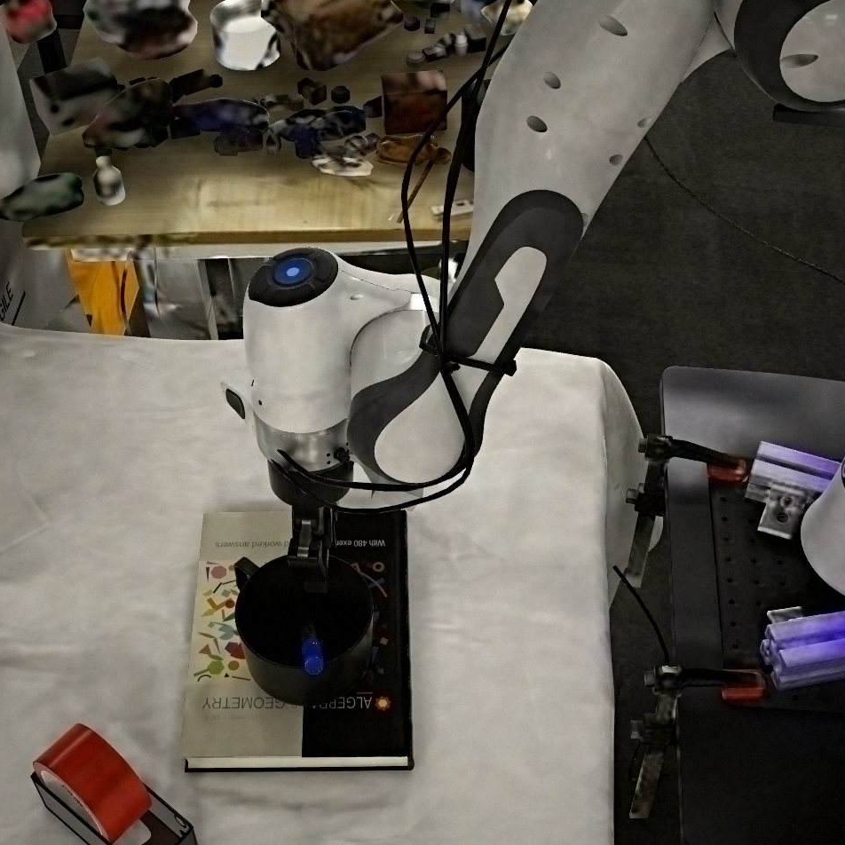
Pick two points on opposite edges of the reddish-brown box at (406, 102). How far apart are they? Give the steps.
Actual size ≈ 8.5 cm
Edge pixels: (381, 105), (447, 99)
Apparent size = √((447 - 381)² + (105 - 99)²) = 66 px
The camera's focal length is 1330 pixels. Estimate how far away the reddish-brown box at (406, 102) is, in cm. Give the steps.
Distance from the camera = focal length × actual size / apparent size = 1330 × 8.5 / 66 = 171.3 cm
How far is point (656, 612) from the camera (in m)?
2.17
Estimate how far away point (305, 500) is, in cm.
113.1
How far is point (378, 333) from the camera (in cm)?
100.6
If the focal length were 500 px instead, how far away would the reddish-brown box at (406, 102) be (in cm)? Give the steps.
Distance from the camera = focal length × actual size / apparent size = 500 × 8.5 / 66 = 64.4 cm
